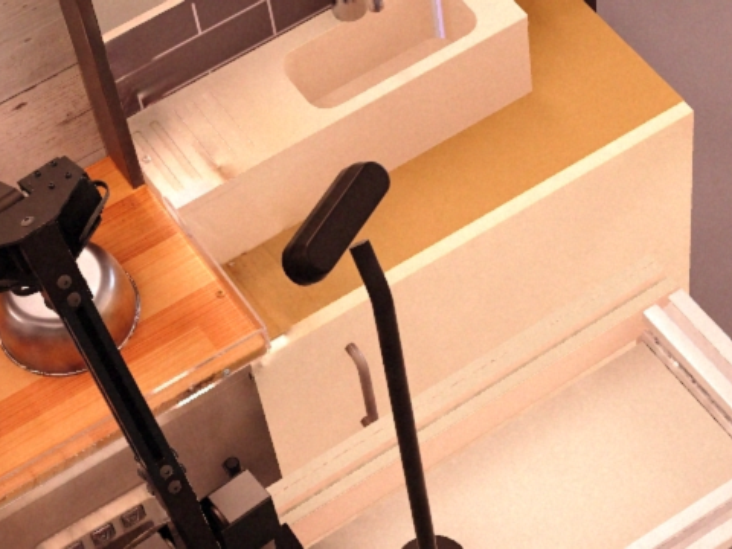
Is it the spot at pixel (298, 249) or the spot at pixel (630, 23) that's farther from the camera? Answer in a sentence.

Of the two, the spot at pixel (298, 249) and the spot at pixel (630, 23), the farther is the spot at pixel (630, 23).

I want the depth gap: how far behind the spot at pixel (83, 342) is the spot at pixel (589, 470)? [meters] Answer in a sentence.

The range offset of the spot at pixel (589, 470) beyond the spot at pixel (83, 342) is 0.32 m.

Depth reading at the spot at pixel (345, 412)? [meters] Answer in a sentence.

The spot at pixel (345, 412) appears at a camera distance of 1.87 m.

